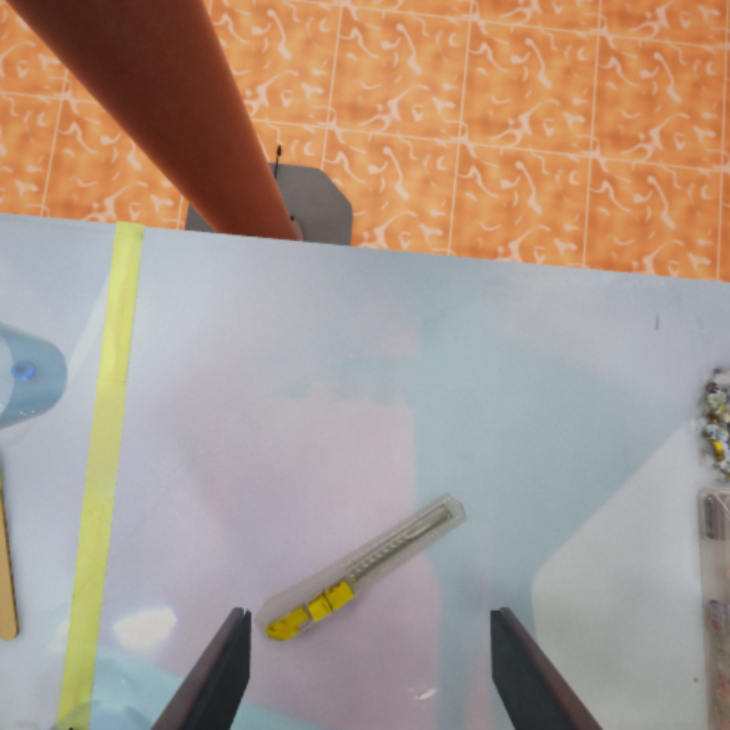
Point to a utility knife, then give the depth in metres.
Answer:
(330, 593), 0.185 metres

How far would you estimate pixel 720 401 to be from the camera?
0.20 meters

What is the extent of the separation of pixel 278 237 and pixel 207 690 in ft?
2.73

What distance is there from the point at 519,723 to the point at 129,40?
54.7 cm

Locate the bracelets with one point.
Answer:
(720,449)

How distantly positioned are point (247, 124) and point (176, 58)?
0.17m

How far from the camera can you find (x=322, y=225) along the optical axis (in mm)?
950

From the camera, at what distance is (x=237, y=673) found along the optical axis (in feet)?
0.31

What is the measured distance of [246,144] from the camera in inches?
20.61

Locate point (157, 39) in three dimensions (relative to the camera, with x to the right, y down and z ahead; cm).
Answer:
(-21.2, -33.1, 33.1)

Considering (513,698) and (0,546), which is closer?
(513,698)

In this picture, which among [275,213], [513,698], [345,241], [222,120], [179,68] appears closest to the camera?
[513,698]

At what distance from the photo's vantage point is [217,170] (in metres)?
0.51

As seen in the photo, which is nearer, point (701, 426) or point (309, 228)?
point (701, 426)

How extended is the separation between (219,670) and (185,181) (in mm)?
629

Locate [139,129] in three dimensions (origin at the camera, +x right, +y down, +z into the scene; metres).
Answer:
(-0.291, -0.304, 0.419)

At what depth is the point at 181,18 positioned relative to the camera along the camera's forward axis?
337 millimetres

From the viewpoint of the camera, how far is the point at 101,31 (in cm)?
30.5

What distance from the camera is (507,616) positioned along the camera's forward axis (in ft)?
0.34
